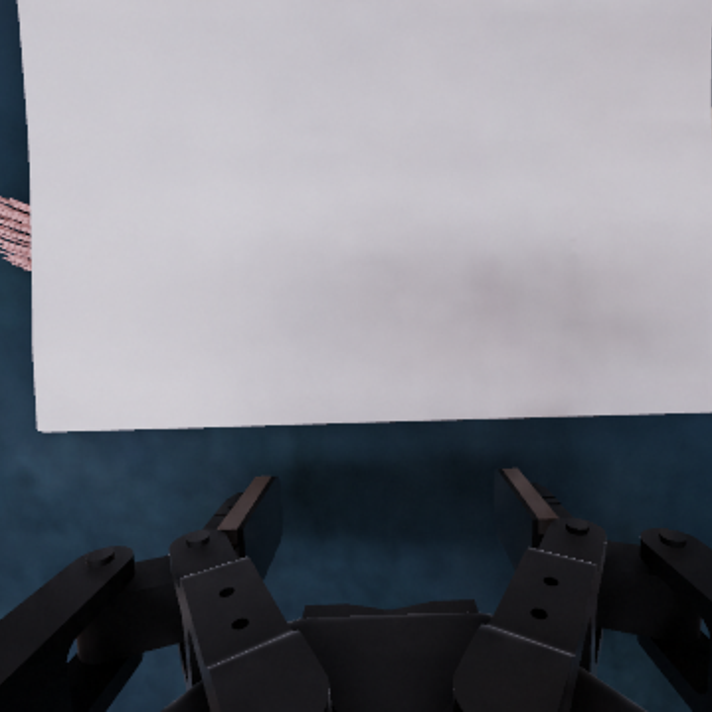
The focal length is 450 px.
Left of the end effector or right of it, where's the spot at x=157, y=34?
left
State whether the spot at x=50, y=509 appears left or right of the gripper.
left
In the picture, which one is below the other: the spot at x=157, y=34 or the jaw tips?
the jaw tips
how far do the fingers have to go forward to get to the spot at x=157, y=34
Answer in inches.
around 0.2 inches
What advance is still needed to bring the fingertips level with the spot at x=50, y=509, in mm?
around 13 millimetres
